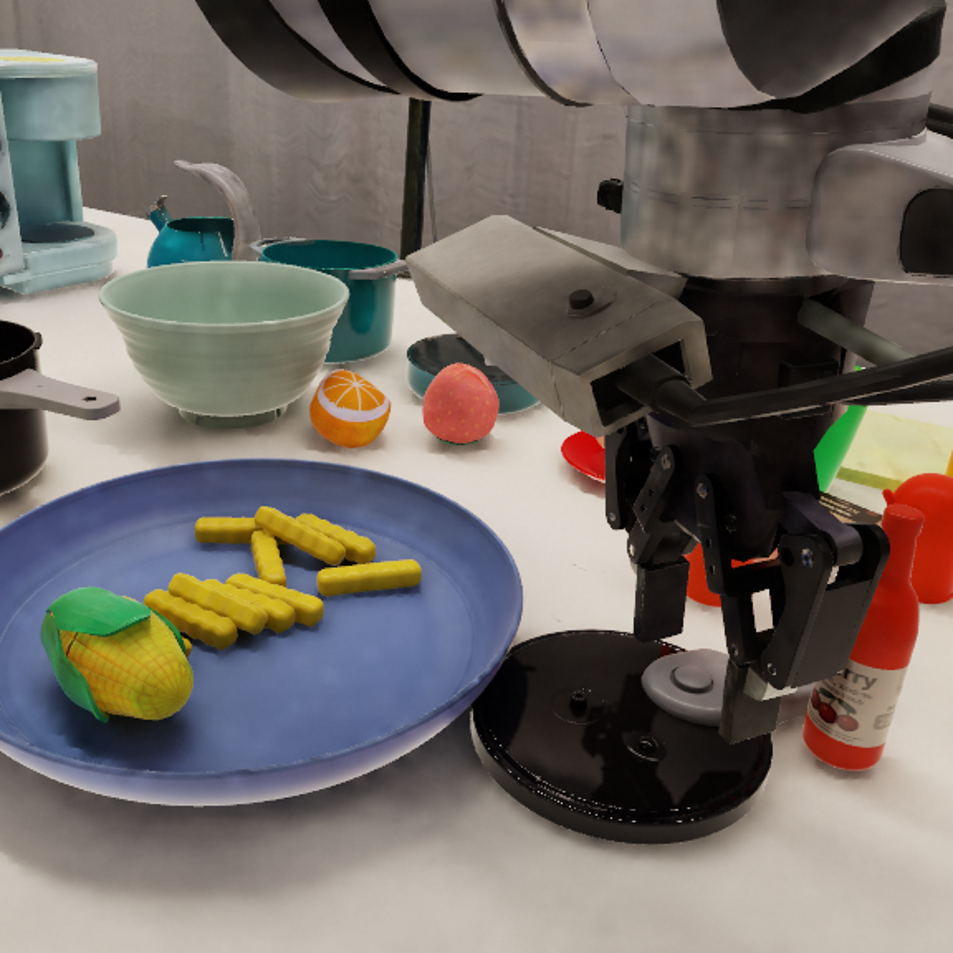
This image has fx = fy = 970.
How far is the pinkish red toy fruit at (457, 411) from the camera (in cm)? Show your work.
Physical size: about 5.3 cm
Opposite edges: (439, 439), (483, 374)
Size in the image = sqrt((483 - 439)^2 + (439 - 374)^2) = 78 px
Distance = focal length * physical size / size in the image = 970 * 5.3 / 78 = 65.9 cm
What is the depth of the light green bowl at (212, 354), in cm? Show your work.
Physical size: about 13.2 cm
Opposite edges: (126, 344), (328, 344)
Size in the image = 328 - 126 = 202 px
Distance = focal length * physical size / size in the image = 970 * 13.2 / 202 = 63.4 cm
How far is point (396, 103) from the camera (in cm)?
127.4
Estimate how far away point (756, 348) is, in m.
0.298
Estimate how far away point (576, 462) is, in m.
0.626
